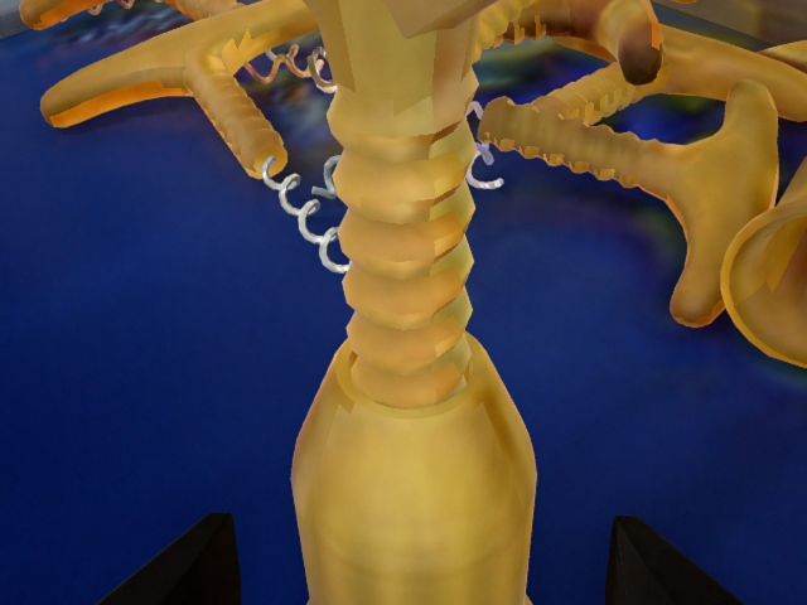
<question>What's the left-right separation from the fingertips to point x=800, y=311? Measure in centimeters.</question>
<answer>right 7.0</answer>
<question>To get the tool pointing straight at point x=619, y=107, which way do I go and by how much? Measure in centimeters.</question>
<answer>right 5.0, then up 2.2</answer>
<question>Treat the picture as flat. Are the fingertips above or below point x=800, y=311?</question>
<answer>below</answer>
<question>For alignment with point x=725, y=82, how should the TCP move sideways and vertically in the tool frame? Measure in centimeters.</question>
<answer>right 7.6, then up 2.8</answer>
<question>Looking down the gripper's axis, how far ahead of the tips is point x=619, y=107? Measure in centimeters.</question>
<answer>13.9</answer>
